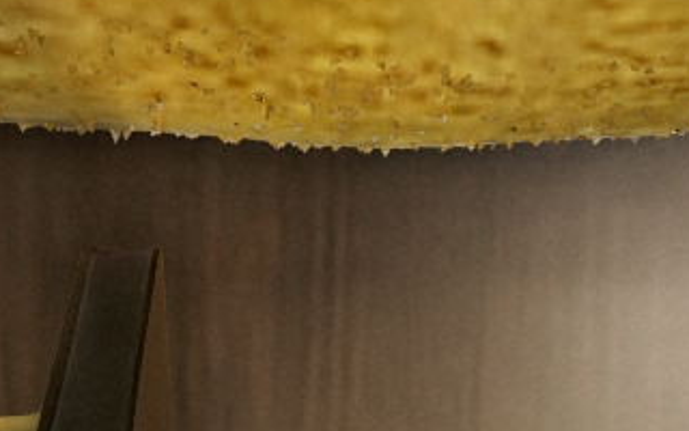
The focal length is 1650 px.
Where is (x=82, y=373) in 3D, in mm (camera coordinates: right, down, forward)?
(-21, 12, 132)

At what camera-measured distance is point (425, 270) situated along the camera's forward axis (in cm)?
17.7

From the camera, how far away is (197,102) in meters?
0.153

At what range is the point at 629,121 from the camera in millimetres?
158

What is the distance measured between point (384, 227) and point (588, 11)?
3.8 centimetres

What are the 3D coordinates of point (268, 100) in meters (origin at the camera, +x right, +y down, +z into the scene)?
(-0.007, -0.011, 0.153)

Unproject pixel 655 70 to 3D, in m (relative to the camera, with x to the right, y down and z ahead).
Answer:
(0.029, -0.013, 0.151)

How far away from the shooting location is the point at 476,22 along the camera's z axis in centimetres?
15.0

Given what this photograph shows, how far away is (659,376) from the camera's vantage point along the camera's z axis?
0.598 ft

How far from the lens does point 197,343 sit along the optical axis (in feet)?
0.585

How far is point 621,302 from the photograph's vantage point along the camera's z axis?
18.0 cm

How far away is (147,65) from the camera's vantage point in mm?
147

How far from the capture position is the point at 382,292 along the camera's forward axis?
178 millimetres

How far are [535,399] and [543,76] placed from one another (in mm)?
45
